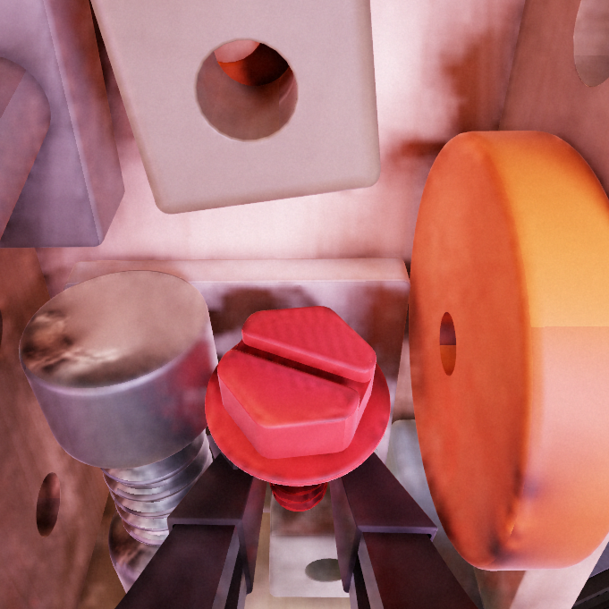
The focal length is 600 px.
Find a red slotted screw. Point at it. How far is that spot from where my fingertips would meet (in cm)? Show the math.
Where the fingertips would meet: at (298, 445), depth ≈ 13.6 cm
Red slotted screw: at (266, 409), depth ≈ 9.7 cm
Forward = object depth - fingertip depth = 9.7 - 13.6 = -3.9 cm
Right of the fingertips ≈ -0.5 cm
Down from the fingertips ≈ -1.6 cm
Straight-line distance = sqrt(forward^2 + right^2 + down^2) = sqrt((-3.9)^2 + (-0.5)^2 + (-1.6)^2) = 4.2 cm
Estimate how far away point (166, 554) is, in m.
0.097
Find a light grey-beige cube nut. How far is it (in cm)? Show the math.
Pixel: (172, 31)
Edges: (116, 81), (374, 65)
Size in pixels = sqrt((374 - 116)^2 + (81 - 65)^2) = 258 px
Physical size ≈ 2.8 cm
Distance from the camera = focal length * physical size / size in pixels = 600 * 2.8 / 258 = 6.5 cm
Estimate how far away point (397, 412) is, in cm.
17.0
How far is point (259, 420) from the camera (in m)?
0.096
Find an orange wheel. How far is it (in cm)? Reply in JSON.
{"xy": [566, 294], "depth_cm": 7.1}
